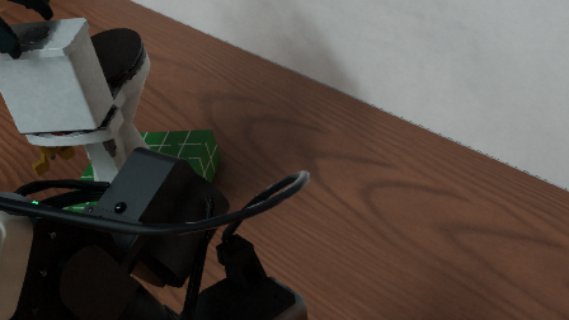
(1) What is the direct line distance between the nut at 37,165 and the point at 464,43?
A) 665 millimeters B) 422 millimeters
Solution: B
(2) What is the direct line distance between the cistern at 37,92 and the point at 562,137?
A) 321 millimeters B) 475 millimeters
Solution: B
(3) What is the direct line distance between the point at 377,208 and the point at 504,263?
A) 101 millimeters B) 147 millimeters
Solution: B
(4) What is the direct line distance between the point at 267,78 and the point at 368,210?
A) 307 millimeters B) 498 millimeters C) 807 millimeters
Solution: A
